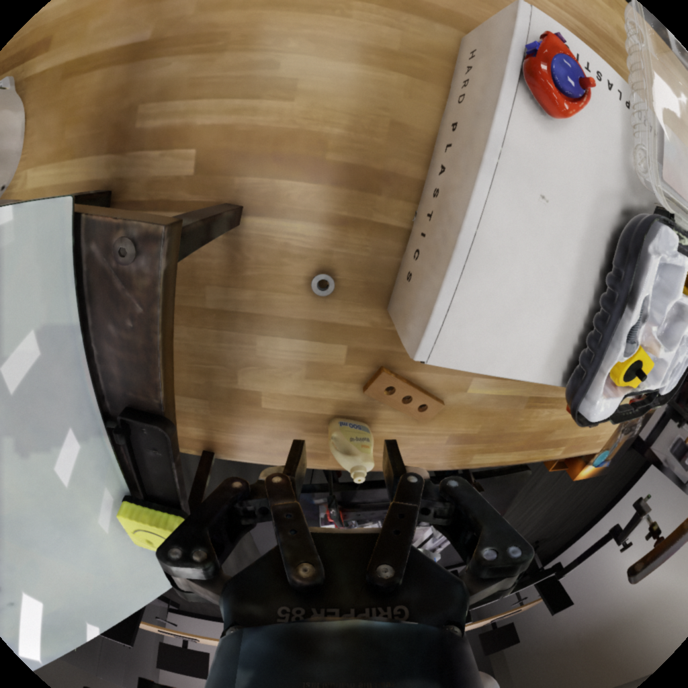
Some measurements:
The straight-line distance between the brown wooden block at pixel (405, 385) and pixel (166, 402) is 11.6 in.
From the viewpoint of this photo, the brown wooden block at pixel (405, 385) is 15.2 in away.
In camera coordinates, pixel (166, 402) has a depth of 5.8 in.
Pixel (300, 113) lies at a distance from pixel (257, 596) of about 13.3 in.
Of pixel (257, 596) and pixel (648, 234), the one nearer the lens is pixel (257, 596).
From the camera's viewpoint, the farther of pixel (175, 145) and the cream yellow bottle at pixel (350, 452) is the cream yellow bottle at pixel (350, 452).
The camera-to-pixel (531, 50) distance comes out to 4.5 in.
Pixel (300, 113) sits 9.3 in from the camera.
